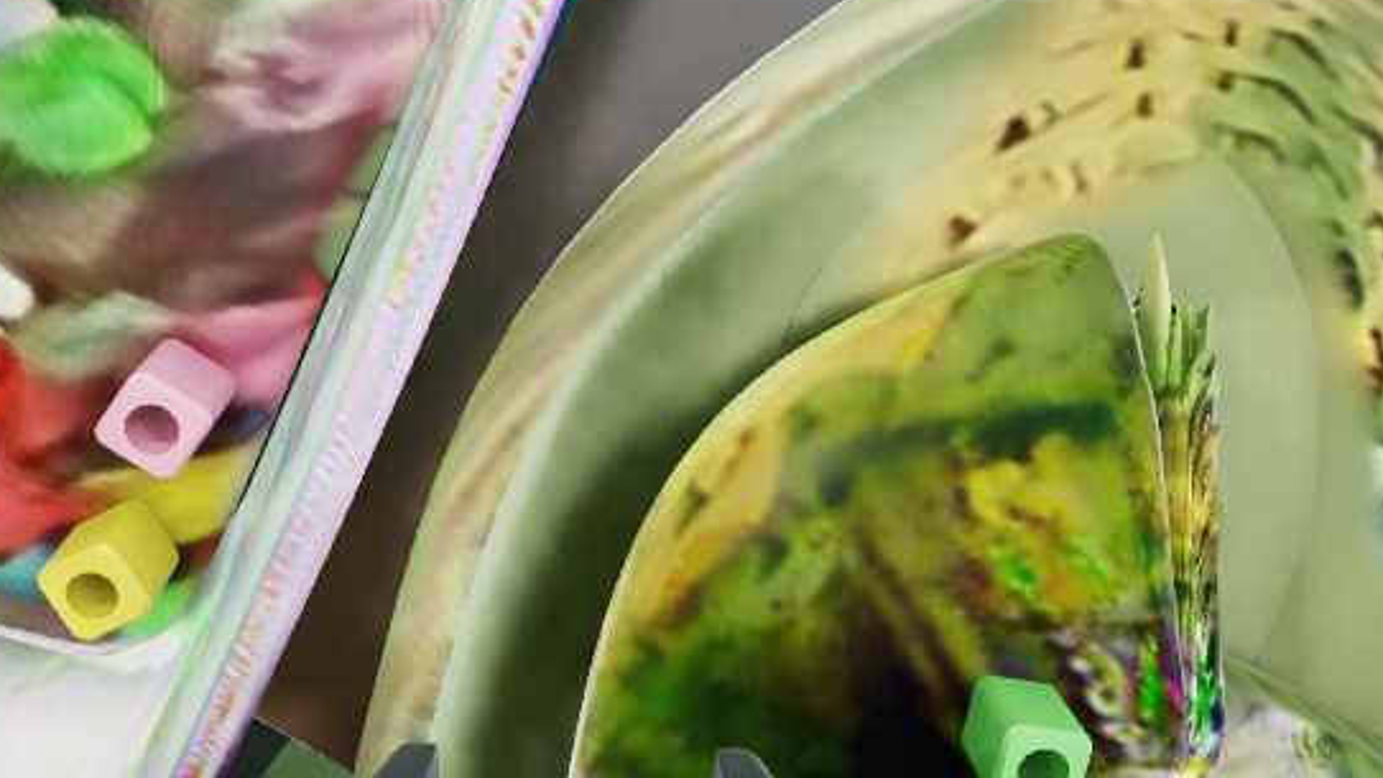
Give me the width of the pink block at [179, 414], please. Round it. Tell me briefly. I'd say 1 cm.
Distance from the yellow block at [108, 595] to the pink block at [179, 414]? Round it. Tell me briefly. Around 3 cm.
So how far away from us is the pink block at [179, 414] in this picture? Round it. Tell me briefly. About 14 cm from the camera.
